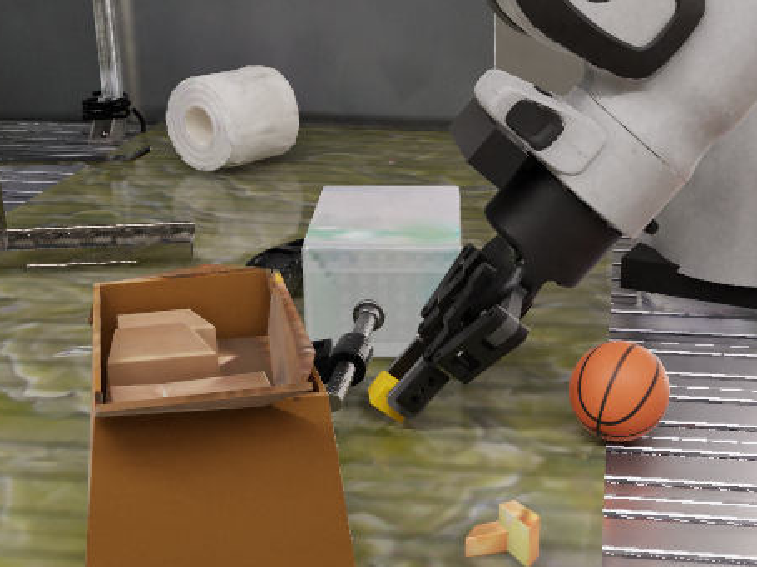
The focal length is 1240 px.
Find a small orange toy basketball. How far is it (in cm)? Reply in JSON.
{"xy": [629, 389], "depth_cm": 73.4}
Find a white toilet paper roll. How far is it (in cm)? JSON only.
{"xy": [195, 117], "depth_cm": 138.1}
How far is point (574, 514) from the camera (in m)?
0.686
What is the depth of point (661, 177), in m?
0.712
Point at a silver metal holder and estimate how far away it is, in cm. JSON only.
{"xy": [163, 246], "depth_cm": 107.8}
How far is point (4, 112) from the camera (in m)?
1.639
